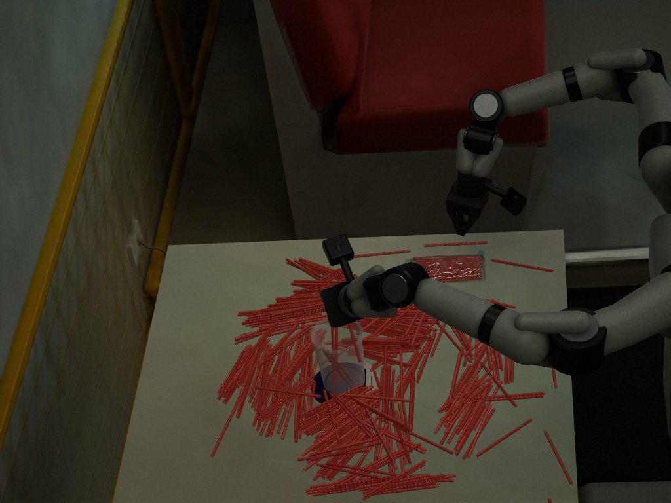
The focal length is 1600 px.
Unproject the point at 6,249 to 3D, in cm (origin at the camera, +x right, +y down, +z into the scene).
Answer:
(-63.4, -0.3, 308.3)

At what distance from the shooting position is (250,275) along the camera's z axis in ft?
10.39

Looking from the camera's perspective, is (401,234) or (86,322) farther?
(401,234)

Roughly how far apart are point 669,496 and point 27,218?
4.732 ft

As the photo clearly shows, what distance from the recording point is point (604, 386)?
3854 millimetres

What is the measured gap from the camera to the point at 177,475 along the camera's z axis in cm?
280.5

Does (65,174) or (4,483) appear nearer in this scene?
(4,483)

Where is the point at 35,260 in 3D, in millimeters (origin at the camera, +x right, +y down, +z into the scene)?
(-610, 19, 3254)

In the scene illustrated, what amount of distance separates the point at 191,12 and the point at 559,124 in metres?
1.17

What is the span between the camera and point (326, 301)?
262.8 centimetres

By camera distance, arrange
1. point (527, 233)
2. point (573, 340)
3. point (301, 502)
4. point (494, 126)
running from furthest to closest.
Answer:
point (527, 233)
point (494, 126)
point (301, 502)
point (573, 340)

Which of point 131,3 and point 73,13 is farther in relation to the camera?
point 131,3

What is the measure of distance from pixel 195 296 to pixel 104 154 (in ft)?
2.54

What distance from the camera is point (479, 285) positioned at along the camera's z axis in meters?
3.07

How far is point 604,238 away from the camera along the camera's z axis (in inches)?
160.53

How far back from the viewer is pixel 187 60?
457.2 cm

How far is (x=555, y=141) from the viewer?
438.9cm

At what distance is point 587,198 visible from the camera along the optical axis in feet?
13.78

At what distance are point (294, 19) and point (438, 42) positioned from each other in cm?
49.1

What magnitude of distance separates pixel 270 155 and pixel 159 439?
1.73 metres

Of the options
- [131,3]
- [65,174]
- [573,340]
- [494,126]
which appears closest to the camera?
[573,340]

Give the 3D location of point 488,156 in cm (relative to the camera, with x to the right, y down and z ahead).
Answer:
(28.4, -17.7, 296.7)

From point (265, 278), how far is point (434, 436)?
1.783ft
